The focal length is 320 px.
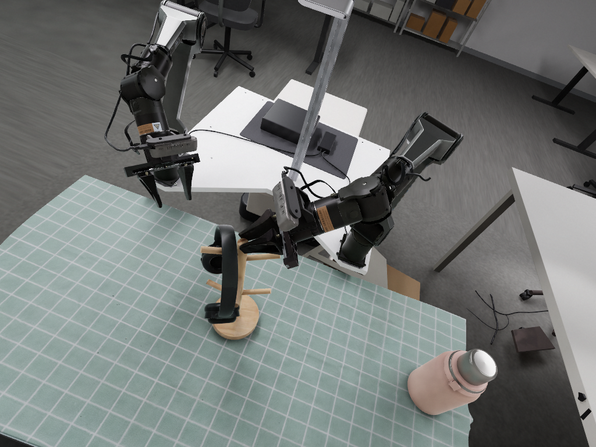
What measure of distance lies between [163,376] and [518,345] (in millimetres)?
1887

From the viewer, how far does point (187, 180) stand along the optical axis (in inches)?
26.50

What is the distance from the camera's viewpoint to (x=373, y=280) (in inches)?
48.90

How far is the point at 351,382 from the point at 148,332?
48.6 cm

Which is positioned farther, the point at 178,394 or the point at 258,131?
the point at 258,131

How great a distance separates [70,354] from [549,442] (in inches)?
81.16

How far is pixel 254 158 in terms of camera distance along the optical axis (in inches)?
44.12

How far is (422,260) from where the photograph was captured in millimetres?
2142

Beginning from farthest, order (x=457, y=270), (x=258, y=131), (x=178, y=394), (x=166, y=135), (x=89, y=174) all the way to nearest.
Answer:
(x=457, y=270)
(x=89, y=174)
(x=258, y=131)
(x=178, y=394)
(x=166, y=135)

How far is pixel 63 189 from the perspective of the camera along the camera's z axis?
1.822 metres

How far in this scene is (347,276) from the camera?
972 millimetres

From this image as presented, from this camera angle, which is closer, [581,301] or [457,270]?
[581,301]

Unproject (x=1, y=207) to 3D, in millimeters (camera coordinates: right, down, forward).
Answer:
(-1521, -82, 1661)

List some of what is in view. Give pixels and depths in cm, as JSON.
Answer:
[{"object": "pink flask", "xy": [433, 384], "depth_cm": 70.9}, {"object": "black headphones", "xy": [224, 311], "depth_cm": 57.9}]

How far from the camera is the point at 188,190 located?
680 millimetres

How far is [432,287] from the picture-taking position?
201.4 cm

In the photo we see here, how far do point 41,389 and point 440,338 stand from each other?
0.942 metres

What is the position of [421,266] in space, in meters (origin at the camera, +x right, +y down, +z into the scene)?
(0.800, 0.278, 2.106)
